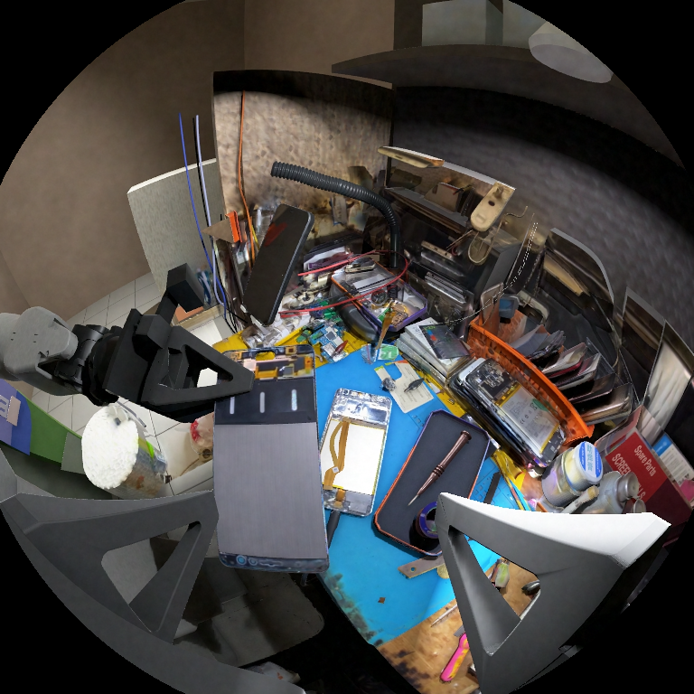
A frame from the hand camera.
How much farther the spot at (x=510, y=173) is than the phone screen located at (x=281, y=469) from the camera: 15.5 cm.
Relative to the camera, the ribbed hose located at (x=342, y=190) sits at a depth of 29.4 cm.
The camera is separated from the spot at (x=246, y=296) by 39.4 cm.
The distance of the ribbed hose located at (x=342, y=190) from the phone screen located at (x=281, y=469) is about 31.3 cm.
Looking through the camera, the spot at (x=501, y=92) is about 23.4 cm away.
